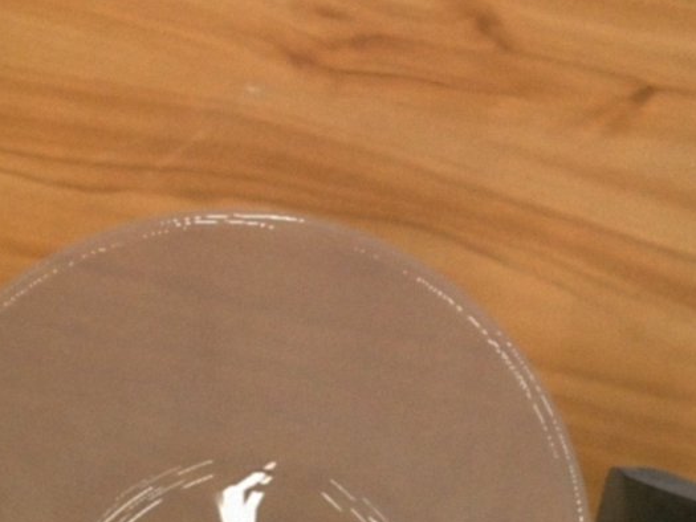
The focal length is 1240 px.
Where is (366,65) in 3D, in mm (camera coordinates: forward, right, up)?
(284, 4, 45)

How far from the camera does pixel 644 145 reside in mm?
278

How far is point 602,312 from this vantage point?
257 millimetres

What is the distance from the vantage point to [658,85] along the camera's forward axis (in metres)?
0.286

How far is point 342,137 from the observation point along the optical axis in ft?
0.900

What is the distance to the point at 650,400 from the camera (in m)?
0.248

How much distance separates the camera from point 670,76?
0.944ft

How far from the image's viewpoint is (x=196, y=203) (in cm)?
26.4

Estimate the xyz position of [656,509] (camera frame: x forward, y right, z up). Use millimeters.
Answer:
(123, 30, -24)

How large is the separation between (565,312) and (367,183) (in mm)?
50

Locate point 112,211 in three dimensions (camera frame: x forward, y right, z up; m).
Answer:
(0.262, -0.050, 0.011)

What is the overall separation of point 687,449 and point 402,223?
7.3 centimetres

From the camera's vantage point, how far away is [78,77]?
0.912 ft

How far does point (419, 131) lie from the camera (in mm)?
276
